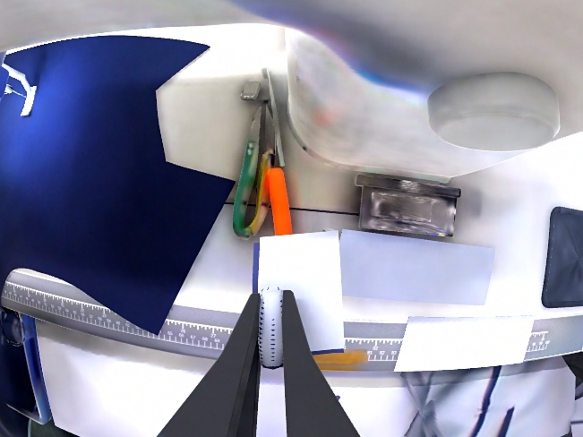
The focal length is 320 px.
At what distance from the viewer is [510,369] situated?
42.2cm

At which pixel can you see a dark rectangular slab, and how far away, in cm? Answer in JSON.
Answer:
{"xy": [582, 267], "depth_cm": 22.3}

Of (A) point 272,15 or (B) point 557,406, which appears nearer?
(A) point 272,15

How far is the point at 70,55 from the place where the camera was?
0.237 meters

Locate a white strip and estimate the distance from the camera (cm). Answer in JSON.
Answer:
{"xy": [463, 336], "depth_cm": 22.6}

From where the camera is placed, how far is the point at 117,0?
2.48 inches

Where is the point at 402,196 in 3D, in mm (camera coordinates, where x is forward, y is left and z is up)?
(218, -79, 16)

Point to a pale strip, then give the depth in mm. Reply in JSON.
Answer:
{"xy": [409, 279], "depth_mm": 227}

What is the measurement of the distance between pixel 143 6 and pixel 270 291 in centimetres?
10.4

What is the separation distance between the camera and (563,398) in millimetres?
455

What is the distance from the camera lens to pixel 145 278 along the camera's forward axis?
0.232 metres

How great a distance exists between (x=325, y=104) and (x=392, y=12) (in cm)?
7.3

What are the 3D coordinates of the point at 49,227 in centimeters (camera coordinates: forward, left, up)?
(23.4, 22.2, -0.6)

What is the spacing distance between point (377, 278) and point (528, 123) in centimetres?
16.9

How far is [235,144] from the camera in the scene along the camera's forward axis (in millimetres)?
233

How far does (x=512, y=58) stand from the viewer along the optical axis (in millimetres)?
66

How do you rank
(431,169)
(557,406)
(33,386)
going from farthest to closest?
(33,386) → (557,406) → (431,169)

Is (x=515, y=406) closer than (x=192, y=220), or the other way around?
(x=192, y=220)

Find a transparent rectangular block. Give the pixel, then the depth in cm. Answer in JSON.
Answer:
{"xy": [391, 202], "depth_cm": 21.9}

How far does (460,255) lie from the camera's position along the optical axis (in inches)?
8.90

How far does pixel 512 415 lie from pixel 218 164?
0.628 metres
